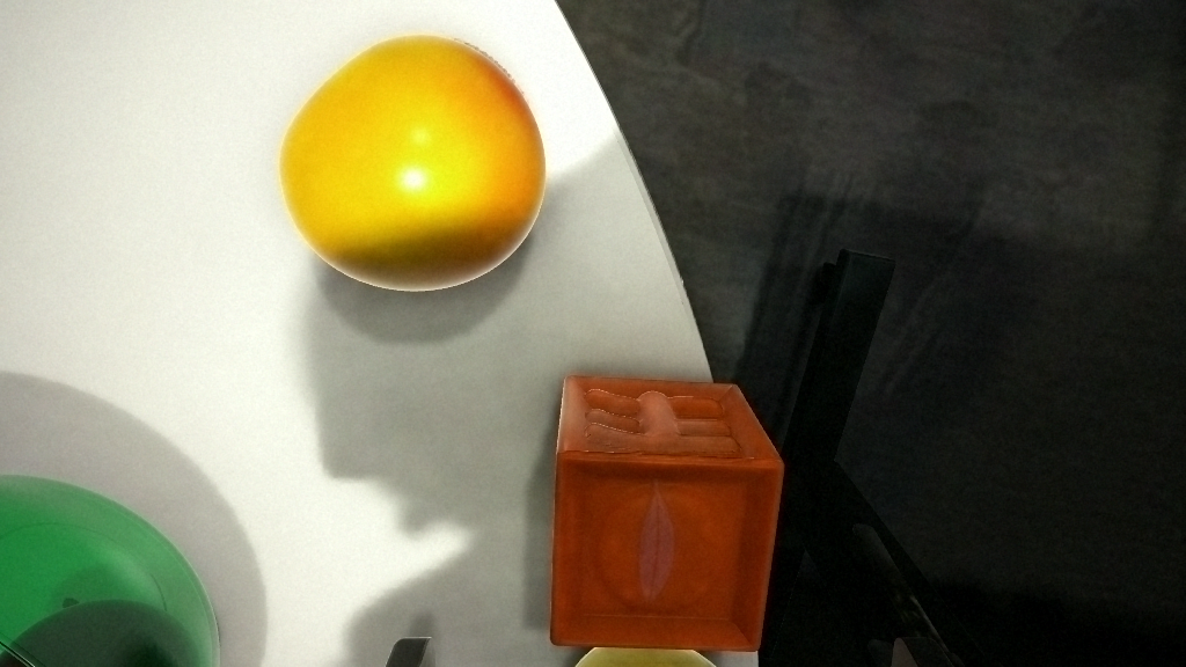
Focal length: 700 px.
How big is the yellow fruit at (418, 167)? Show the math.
Physical span ≈ 5.8 cm
Edge pixels: (325, 261), (509, 77)
Span in pixels = √((509 − 325)² + (261 − 77)²) = 260 px
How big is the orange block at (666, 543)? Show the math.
Physical span ≈ 7.4 cm
Edge pixels: (662, 649), (673, 380)
Span in pixels = √((673 − 662)² + (649 − 380)²) = 269 px
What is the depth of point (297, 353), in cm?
21.0
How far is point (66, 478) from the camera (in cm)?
22.1
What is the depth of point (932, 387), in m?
1.00
